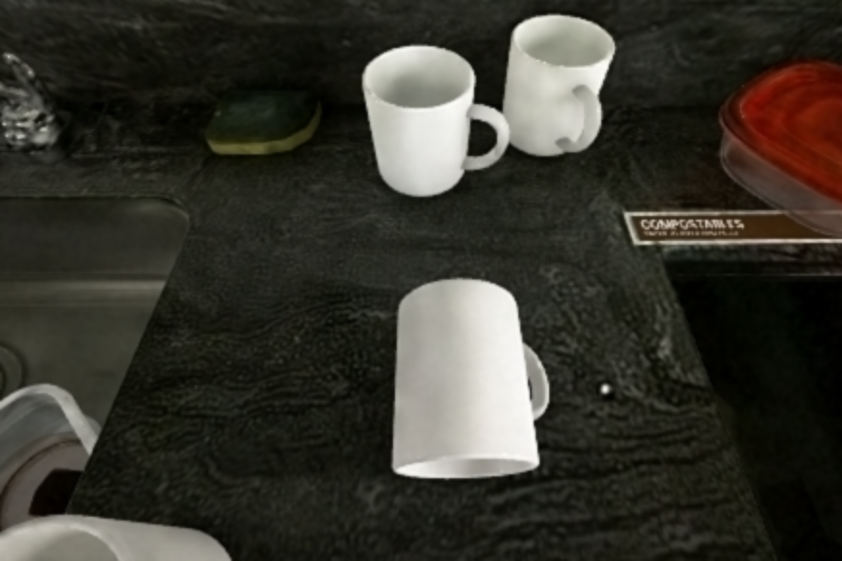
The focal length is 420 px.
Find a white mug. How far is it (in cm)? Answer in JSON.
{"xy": [438, 347], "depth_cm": 19.9}
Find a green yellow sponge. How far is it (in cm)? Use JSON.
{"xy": [241, 122], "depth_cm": 36.7}
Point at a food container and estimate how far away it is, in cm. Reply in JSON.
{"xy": [790, 191], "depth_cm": 31.2}
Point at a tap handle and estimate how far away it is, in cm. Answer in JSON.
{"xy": [35, 97], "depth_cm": 29.6}
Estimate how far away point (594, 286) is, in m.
0.297
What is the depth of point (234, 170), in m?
0.360
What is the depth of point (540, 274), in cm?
30.2
